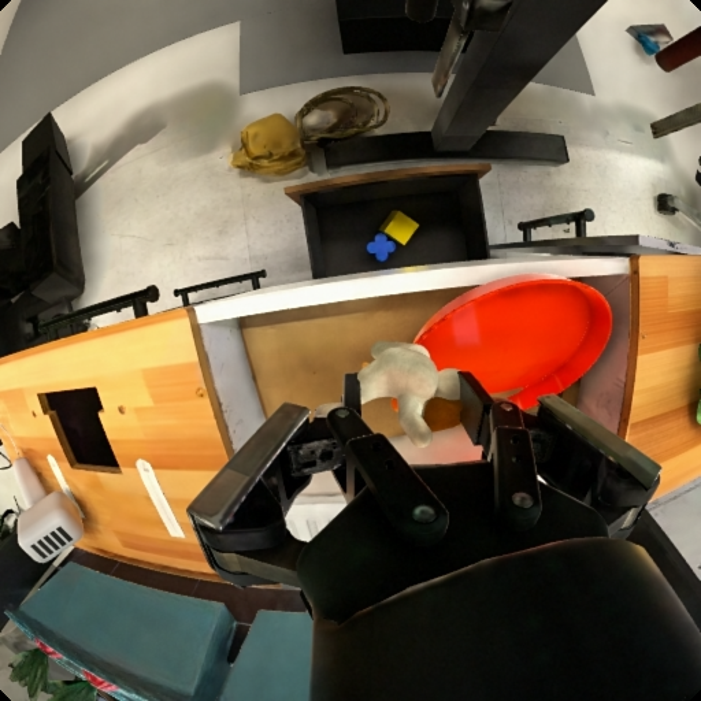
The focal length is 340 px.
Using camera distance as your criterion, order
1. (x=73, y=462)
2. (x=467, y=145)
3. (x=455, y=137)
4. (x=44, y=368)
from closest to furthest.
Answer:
1. (x=44, y=368)
2. (x=73, y=462)
3. (x=455, y=137)
4. (x=467, y=145)

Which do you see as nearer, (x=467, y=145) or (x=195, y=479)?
(x=195, y=479)

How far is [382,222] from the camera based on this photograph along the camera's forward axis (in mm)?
523

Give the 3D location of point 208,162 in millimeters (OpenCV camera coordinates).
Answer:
(-355, -471, 699)

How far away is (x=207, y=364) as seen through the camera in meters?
0.230

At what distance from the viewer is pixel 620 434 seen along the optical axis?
0.220 m

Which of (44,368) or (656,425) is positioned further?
(44,368)

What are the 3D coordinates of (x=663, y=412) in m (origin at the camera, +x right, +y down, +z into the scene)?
(0.280, 0.056, 0.205)

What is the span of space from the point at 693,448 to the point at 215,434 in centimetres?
46.6

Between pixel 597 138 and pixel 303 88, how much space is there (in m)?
0.787

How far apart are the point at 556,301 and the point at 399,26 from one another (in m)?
0.728

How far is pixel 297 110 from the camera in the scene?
0.656m

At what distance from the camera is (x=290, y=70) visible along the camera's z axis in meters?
0.621

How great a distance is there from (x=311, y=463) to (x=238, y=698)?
0.208 m

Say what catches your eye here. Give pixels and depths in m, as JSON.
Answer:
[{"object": "white toy", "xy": [418, 396], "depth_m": 0.150}]

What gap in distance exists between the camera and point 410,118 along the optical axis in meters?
0.648

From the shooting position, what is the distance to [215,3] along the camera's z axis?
546mm

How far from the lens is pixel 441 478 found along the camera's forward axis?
8.9 cm
